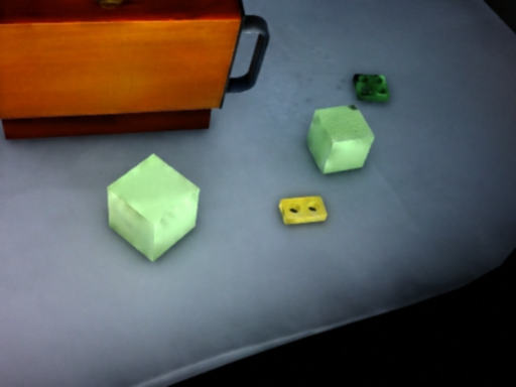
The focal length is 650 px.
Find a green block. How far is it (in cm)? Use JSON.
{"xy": [339, 130], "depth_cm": 69.1}
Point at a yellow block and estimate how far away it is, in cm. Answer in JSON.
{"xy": [285, 205], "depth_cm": 67.0}
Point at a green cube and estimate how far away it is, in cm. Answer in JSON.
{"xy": [147, 216], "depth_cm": 57.4}
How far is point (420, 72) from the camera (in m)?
0.856
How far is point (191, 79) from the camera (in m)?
0.614
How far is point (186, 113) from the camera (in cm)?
70.7
